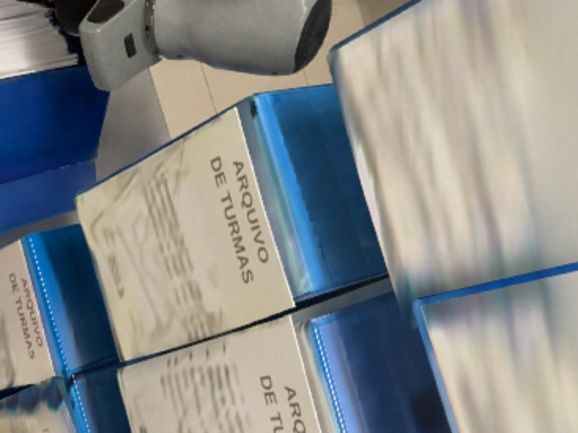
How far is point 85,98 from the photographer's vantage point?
954 mm

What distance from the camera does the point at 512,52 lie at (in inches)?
16.39

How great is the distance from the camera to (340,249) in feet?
1.862

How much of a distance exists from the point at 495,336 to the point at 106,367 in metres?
0.483

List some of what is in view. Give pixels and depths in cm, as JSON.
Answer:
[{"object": "closed file box", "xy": [191, 213], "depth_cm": 62.8}]

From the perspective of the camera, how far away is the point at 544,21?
0.402 meters

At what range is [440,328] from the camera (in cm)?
47.6

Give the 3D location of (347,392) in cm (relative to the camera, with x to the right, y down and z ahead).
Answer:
(3.4, 10.3, 55.7)

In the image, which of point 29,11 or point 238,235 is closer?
point 238,235

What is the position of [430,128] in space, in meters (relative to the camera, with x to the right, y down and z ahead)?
(0.068, -0.042, 0.460)

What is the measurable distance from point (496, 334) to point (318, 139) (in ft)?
0.608

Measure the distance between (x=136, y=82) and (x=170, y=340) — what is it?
642mm

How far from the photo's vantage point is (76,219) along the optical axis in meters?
1.157

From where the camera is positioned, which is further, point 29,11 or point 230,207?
point 29,11

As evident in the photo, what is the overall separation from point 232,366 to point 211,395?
0.113 ft

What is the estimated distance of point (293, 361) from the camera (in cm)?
56.5

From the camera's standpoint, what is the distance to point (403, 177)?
18.86 inches
